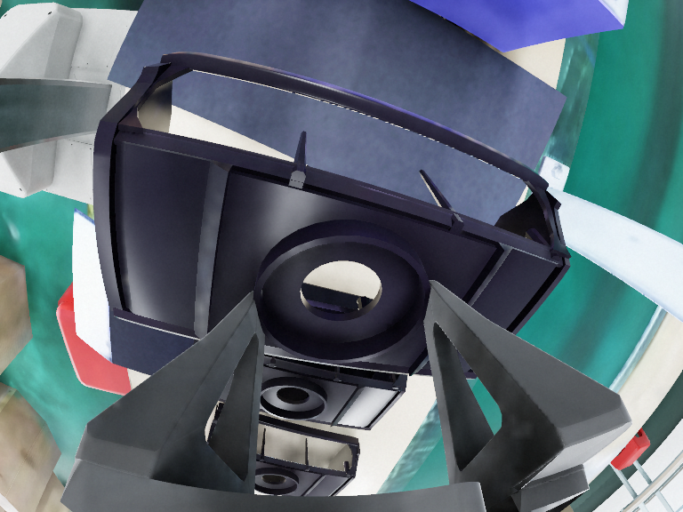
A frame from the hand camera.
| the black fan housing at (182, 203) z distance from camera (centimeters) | 9.3 |
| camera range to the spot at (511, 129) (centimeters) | 26.5 |
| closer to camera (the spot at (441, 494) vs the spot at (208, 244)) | spot at (441, 494) |
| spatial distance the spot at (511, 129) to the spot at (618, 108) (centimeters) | 17.0 |
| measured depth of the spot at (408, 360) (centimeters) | 14.6 |
